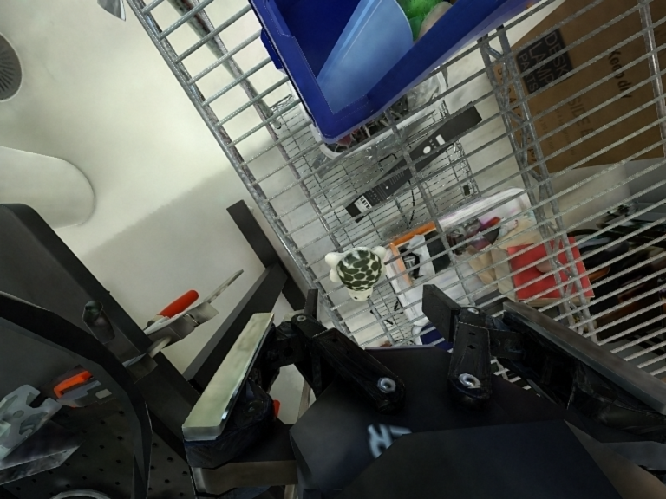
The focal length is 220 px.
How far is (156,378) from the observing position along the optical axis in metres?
0.234

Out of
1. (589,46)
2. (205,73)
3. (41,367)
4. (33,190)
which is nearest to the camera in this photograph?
(205,73)

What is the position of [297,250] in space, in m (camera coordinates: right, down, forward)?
(-0.039, 0.001, 0.240)

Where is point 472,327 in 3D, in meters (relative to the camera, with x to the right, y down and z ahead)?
(0.060, 0.033, 0.096)

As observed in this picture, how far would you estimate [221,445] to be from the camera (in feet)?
0.192

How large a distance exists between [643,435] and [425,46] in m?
0.156

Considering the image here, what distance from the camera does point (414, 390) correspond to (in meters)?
0.073

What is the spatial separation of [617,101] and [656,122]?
24.18 inches

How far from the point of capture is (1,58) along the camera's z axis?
0.786 meters

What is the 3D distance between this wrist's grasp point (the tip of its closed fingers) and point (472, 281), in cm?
68.0

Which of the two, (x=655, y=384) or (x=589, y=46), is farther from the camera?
(x=589, y=46)

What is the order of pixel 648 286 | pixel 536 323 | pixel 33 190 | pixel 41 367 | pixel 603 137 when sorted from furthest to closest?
pixel 648 286
pixel 33 190
pixel 603 137
pixel 41 367
pixel 536 323

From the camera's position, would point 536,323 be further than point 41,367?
No

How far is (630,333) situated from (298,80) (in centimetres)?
146.9

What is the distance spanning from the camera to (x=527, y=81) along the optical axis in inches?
28.15

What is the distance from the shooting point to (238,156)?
0.743 ft

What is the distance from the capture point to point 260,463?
0.060m

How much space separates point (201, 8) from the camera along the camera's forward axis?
0.614 feet

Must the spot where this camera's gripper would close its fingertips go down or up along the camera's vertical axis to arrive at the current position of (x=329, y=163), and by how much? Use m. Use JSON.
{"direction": "up", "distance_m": 0.118}

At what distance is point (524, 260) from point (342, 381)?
563 mm

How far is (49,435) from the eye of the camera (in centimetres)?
22.2

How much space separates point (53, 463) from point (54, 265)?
21.6 centimetres

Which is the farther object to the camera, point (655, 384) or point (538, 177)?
point (538, 177)

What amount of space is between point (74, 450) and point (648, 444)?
424mm

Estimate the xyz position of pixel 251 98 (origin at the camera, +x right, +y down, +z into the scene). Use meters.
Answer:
(-0.075, -0.139, 0.206)

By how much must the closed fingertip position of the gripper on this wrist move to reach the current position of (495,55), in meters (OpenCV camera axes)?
(0.124, -0.214, 0.037)

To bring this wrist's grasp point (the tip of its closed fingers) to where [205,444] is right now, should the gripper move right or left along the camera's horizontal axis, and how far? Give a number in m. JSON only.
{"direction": "left", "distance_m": 0.060}
